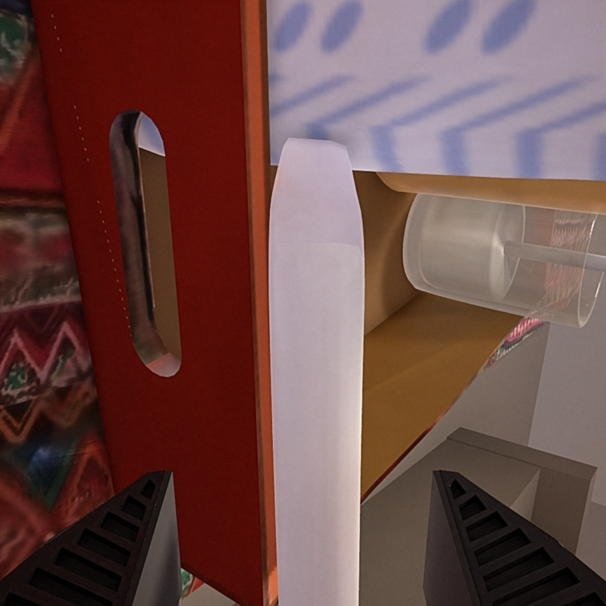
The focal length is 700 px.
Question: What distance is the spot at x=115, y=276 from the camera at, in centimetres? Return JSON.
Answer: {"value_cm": 19.0}

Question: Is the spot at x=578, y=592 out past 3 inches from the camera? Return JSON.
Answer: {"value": true}

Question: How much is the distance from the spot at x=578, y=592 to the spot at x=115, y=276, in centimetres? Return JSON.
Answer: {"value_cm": 13.7}

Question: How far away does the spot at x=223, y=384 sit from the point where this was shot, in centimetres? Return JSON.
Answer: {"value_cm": 18.0}

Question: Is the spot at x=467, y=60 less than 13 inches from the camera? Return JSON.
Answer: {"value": true}

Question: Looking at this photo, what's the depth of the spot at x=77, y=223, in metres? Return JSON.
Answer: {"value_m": 0.195}

